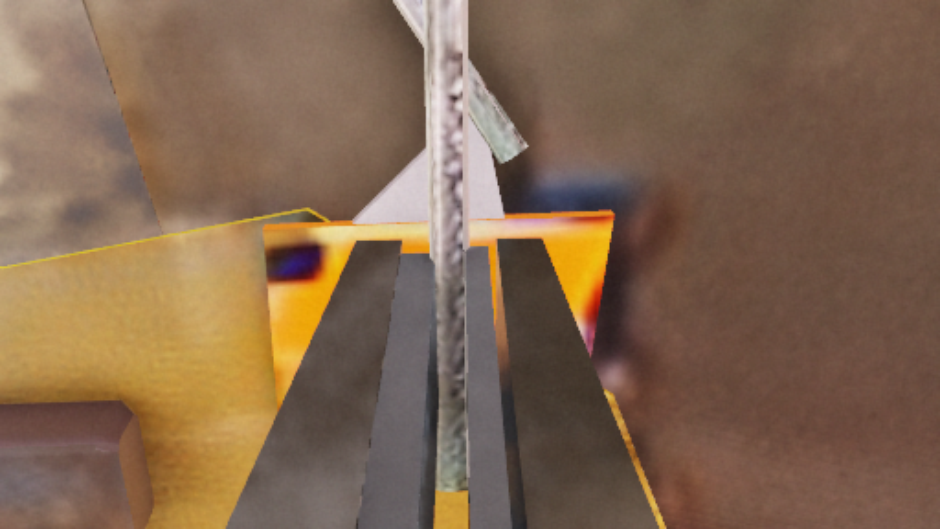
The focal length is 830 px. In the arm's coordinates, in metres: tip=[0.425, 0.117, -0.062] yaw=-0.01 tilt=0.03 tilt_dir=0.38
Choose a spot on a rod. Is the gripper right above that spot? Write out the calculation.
Rod: at (505, 142)
Going straight down, the gripper lands at: (446, 217)
Offset right in the picture ≈ 0.007 m
Offset up in the picture ≈ 0.009 m
Picture right, in the arm's axes = (cos(yaw), sin(yaw)) = (cos(-0.01), sin(-0.01)) = (1.000, -0.010)
Picture up, in the arm's axes = (-sin(yaw), cos(yaw)) = (0.010, 1.000)
Move = offset right · picture right + offset up · picture up = 0.007 · (1.000, -0.010) + 0.009 · (0.010, 1.000) = (0.007, 0.009) m
Target = tip + move = (0.425, 0.117) + (0.007, 0.009) = (0.432, 0.126) m
Length of the move = √(0.007² + 0.009²) = 0.011 m
Lined up (within 0.02 m)? 0.011 < 0.02, so yes
